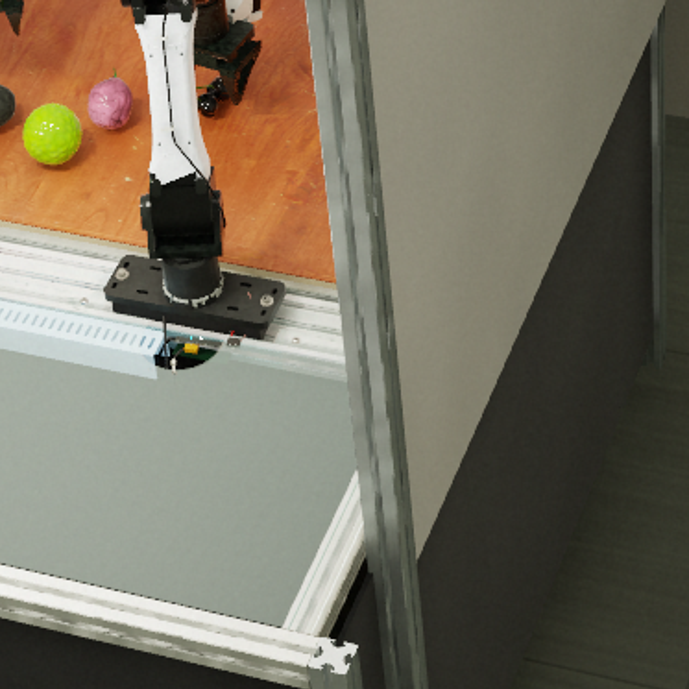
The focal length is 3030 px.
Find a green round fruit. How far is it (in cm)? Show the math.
Location: (50, 139)
Edges: (31, 112), (73, 155)
Size in pixels = sqrt((73 - 31)**2 + (155 - 112)**2) = 60 px
Physical size ~ 7.1 cm
Distance = focal length * physical size / size in pixels = 3030 * 7.1 / 60 = 358.6 cm
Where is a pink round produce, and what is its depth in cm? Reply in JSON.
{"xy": [111, 113], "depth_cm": 362.9}
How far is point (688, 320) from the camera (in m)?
4.36
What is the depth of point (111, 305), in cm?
345.1
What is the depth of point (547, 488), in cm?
384.7
